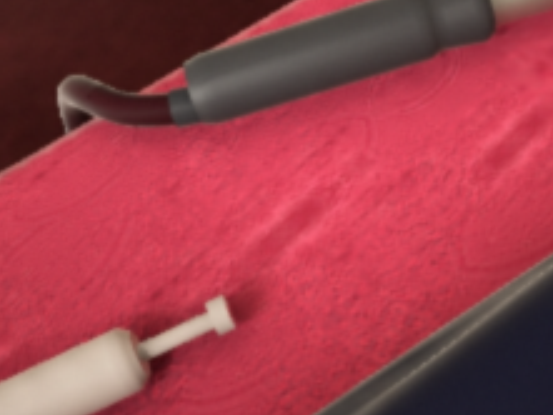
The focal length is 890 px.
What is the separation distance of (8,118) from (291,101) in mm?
1249

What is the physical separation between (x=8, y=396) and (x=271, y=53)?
151mm

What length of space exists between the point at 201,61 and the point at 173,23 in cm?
123.8

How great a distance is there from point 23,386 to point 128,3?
1391 millimetres

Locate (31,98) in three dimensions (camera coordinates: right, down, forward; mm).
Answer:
(-410, -185, 1529)

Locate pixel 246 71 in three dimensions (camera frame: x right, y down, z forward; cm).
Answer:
(-1.1, -5.3, 34.2)

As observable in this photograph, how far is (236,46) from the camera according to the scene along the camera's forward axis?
34.8 centimetres

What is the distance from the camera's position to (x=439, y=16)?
33.6 cm

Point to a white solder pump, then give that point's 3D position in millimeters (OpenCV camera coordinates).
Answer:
(101, 373), at (-55, 52, 294)

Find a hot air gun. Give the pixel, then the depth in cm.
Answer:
[376,48], 33.9 cm

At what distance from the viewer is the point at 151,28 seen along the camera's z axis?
1.55 m

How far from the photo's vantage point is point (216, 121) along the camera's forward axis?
354 mm

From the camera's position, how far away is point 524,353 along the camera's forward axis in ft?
0.57

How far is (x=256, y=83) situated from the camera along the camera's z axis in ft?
1.13

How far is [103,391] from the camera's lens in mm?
295

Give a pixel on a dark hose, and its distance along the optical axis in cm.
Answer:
(111,108), 36.5 cm

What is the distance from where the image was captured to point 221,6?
1.54 metres
